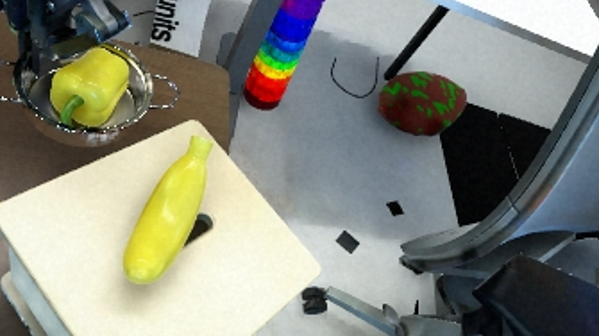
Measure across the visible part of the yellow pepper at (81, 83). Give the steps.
Physical size ≈ 4.8 cm
Endpoints: (59, 70), (115, 105)
Size in pixels = √((115 − 59)² + (105 − 70)²) = 66 px
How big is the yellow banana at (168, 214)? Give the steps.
Physical size ≈ 9.5 cm
Endpoints: (135, 282), (207, 139)
Size in pixels = √((207 − 135)² + (282 − 139)²) = 160 px
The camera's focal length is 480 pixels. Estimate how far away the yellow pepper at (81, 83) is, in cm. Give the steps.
Distance = focal length × physical size / size in pixels = 480 × 4.8 / 66 = 34.9 cm
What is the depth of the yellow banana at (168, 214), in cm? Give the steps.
Distance = focal length × physical size / size in pixels = 480 × 9.5 / 160 = 28.5 cm
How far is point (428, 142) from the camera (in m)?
1.76
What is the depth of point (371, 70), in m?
1.86
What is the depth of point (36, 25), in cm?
33.6
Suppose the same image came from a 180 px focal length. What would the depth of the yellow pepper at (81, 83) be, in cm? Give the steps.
Distance = focal length × physical size / size in pixels = 180 × 4.8 / 66 = 13.1 cm
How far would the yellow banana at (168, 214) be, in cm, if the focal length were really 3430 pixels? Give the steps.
Distance = focal length × physical size / size in pixels = 3430 × 9.5 / 160 = 203.7 cm
